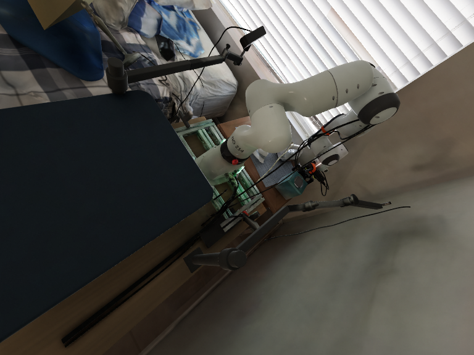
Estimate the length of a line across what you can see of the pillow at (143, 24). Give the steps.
True size ~ 16.9 cm
Endpoints: (138, 33), (154, 8)
Size in the image = sqrt((154 - 138)**2 + (33 - 8)**2) = 30 px
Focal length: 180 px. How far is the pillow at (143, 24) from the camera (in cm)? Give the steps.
Depth = focal length * true size / size in the image = 180 * 16.9 / 30 = 101.4 cm
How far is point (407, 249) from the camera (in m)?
0.610
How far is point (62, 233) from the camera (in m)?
0.328
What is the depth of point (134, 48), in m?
0.994
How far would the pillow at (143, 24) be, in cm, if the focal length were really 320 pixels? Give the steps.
Depth = focal length * true size / size in the image = 320 * 16.9 / 30 = 180.3 cm
